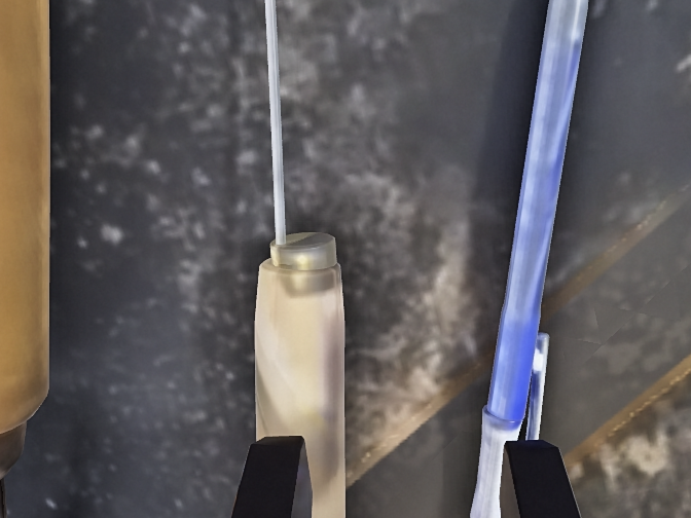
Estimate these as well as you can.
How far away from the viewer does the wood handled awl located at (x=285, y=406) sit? 5 inches
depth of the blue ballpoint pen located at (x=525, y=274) 5 inches
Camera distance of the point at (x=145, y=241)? 6 inches
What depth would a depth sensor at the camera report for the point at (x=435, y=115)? 6 inches
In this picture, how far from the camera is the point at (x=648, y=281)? 6 inches
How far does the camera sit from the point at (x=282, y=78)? 5 inches
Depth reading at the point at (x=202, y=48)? 5 inches
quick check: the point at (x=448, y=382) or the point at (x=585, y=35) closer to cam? the point at (x=585, y=35)
